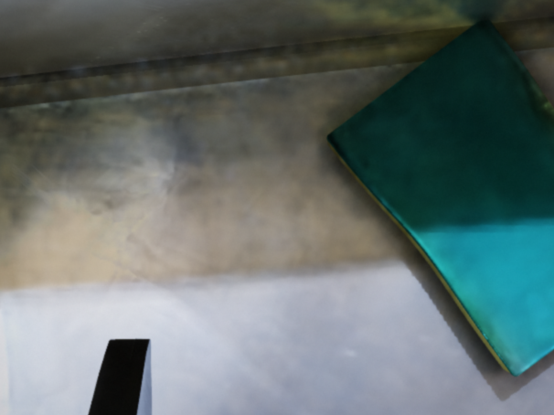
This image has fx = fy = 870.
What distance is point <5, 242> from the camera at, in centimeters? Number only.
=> 34.5
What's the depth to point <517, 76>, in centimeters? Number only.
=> 33.2
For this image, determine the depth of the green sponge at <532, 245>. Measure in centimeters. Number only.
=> 32.7
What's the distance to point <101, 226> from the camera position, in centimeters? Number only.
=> 34.6
